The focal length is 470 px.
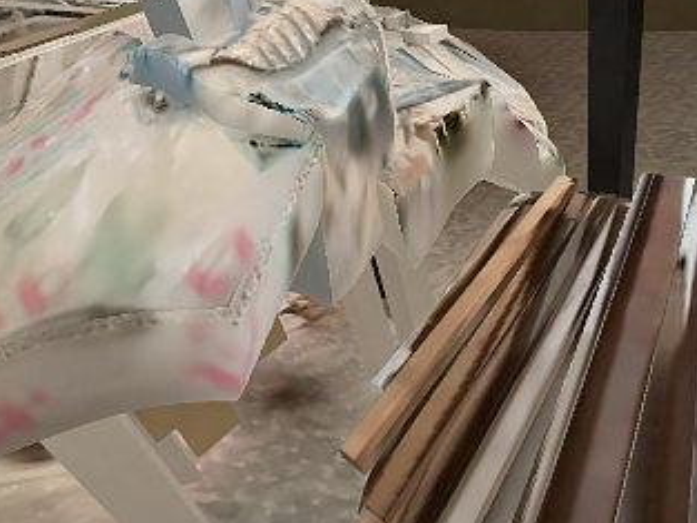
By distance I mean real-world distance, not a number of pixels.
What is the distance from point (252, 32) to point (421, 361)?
24.4 centimetres

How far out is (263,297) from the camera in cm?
25.1

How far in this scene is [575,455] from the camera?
22.4 cm

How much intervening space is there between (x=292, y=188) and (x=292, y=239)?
1.13 inches

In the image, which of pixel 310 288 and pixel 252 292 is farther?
pixel 310 288

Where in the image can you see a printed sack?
(16, 346)

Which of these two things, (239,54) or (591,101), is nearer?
(239,54)

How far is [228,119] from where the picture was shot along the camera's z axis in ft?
0.875

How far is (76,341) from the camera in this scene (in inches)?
8.87

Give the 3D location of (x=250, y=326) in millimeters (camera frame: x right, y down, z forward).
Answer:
(-50, 30, 246)

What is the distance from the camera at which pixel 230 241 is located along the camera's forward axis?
0.246 m

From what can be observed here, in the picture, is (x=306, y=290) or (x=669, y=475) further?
(x=306, y=290)

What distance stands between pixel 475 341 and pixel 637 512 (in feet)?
0.389

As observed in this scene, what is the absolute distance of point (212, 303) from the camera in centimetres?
23.5

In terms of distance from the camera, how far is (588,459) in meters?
0.221

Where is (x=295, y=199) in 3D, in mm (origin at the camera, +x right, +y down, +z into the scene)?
(-30, -37, 259)

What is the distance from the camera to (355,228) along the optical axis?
12.54 inches

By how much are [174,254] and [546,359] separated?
0.223m
